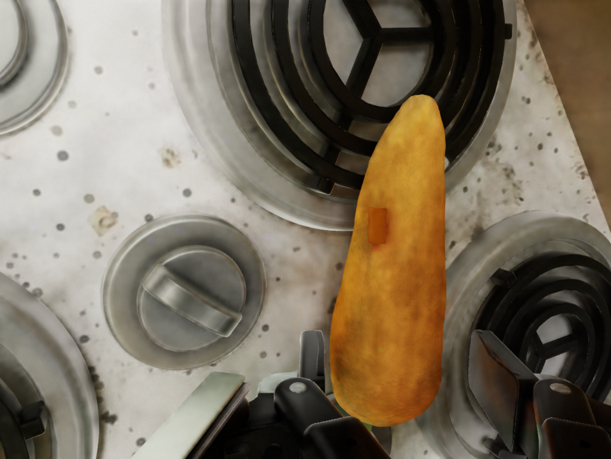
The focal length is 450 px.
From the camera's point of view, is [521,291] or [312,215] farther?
[521,291]

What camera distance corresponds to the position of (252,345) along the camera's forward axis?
0.17 meters

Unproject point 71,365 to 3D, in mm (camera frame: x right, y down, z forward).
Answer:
(-69, 40, 133)

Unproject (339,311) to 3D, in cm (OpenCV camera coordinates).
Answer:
(1.2, 2.8, 15.5)

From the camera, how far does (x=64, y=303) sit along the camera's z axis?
138 millimetres

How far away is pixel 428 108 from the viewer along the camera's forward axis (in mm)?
128

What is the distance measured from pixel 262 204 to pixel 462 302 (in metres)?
0.10

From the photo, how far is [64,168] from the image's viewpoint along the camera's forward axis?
0.431 ft

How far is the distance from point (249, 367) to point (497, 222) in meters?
0.13

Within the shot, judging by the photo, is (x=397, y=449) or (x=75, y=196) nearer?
(x=75, y=196)

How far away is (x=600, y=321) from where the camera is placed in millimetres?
220

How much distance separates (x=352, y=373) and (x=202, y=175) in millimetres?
81

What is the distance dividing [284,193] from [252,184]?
11mm

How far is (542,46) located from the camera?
0.641 feet

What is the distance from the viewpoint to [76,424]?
134 millimetres

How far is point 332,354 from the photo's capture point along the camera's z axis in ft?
0.53

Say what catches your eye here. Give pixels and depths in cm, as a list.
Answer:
- hob knob [178,301]: 13.2 cm
- toy carrot [400,260]: 13.3 cm

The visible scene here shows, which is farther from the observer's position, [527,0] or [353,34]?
[527,0]
